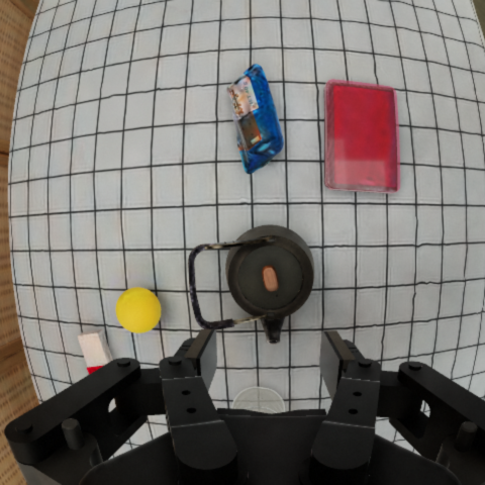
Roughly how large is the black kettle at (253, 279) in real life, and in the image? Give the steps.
Actual size: about 11.4 cm
Endpoints: (188, 264), (310, 293)
Size in the image = sqrt((310 - 188)^2 + (293 - 264)^2) = 125 px
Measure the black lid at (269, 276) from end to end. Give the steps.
Actual size: about 5.9 cm
Endpoints: (256, 305), (284, 248)
Size in the image = sqrt((284 - 256)^2 + (305 - 248)^2) = 64 px
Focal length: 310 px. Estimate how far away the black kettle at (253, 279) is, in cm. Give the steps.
Depth = focal length * actual size / size in the image = 310 * 11.4 / 125 = 28.3 cm
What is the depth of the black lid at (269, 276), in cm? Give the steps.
Depth = focal length * actual size / size in the image = 310 * 5.9 / 64 = 28.6 cm
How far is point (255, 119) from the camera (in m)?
0.288
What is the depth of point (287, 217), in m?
0.336
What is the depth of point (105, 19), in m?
0.318
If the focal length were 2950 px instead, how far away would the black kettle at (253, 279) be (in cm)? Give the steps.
Depth = focal length * actual size / size in the image = 2950 * 11.4 / 125 = 269.0 cm
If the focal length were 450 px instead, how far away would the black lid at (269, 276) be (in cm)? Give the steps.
Depth = focal length * actual size / size in the image = 450 * 5.9 / 64 = 41.5 cm
